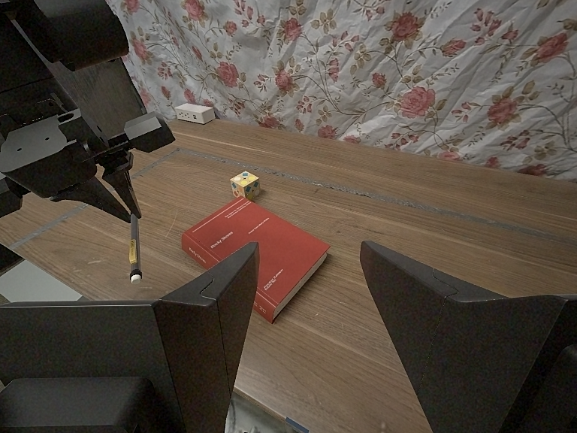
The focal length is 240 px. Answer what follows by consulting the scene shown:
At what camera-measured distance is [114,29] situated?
8.99 inches

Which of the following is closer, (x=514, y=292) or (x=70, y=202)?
(x=514, y=292)

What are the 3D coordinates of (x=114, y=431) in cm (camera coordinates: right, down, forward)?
(-2.5, 3.1, 3.4)

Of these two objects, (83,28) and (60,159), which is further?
(83,28)

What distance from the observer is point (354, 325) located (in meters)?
0.358

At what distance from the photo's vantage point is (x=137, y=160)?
2.425ft

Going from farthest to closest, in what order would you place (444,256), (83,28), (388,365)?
(444,256), (388,365), (83,28)

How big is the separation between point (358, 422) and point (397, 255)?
296 mm

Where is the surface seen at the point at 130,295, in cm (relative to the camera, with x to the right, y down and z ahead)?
(-26.7, 13.4, 40.1)

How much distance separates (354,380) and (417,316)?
0.991 feet

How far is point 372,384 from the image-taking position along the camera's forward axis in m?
0.303

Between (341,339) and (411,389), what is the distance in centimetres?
9.8

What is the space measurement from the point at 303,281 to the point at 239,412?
55.4 centimetres

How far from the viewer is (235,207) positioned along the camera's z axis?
50.7cm

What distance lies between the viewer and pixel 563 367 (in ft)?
0.129

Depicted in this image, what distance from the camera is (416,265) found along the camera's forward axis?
0.258ft

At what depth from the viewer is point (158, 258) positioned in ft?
1.498

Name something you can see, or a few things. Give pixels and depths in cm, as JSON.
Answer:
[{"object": "mechanical pencil", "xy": [134, 253], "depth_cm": 24.0}, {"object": "white socket box", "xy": [193, 110], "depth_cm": 91.9}, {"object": "puzzle cube", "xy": [248, 183], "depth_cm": 55.1}]
